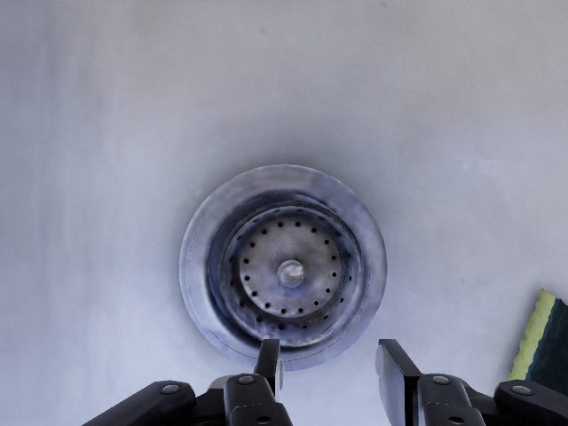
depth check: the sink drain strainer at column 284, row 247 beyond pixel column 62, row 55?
yes
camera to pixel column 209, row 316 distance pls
230 mm
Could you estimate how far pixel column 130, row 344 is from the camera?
231 mm
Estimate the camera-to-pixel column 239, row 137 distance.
221 mm
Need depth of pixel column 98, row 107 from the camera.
217 mm
